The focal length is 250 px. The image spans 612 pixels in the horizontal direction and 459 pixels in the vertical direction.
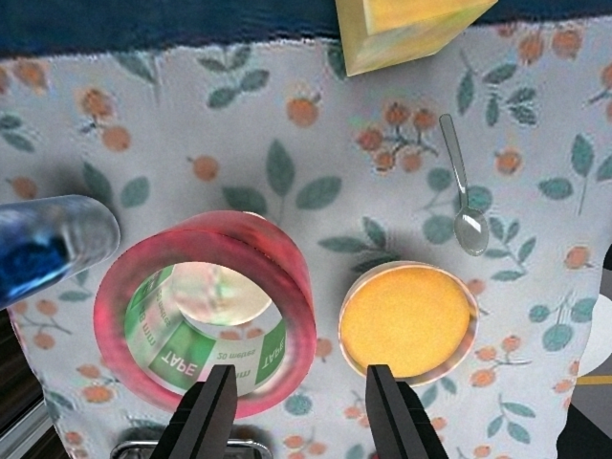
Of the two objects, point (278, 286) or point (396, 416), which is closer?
point (396, 416)

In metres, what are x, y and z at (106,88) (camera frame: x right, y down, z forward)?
(-0.165, -0.117, 0.210)

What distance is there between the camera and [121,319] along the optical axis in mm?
119

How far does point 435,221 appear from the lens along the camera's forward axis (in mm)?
240

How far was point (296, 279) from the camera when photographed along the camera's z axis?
12.0 centimetres

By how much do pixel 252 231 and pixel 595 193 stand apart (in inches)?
12.46

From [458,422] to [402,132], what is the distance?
0.339 metres

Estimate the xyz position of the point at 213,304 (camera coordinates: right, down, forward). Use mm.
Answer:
(-68, 56, 187)

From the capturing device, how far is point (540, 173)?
230 mm

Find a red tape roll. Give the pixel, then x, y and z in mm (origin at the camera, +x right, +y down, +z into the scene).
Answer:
(121, 314), at (-86, 40, 119)

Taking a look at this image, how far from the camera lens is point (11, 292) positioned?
0.497ft

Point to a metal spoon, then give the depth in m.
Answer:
(473, 233), 0.241 m

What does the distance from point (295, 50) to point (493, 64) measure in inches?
6.41

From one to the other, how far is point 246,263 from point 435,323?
0.606ft

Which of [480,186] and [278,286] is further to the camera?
[480,186]

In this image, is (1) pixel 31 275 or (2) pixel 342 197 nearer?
(1) pixel 31 275

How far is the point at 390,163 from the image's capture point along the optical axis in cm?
22.7

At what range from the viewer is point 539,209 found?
23.8 cm

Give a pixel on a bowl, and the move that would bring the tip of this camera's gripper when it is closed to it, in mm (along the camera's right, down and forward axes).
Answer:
(381, 270), offset (61, -27, 108)

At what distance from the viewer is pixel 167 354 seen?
0.144m
